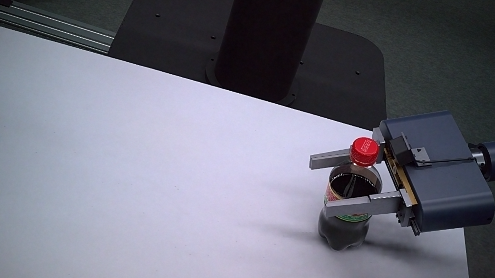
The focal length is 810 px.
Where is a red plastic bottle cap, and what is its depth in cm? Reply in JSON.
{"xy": [364, 146], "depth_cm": 88.8}
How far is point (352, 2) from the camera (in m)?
2.795
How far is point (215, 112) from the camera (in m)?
1.121
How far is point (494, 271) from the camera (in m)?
2.007
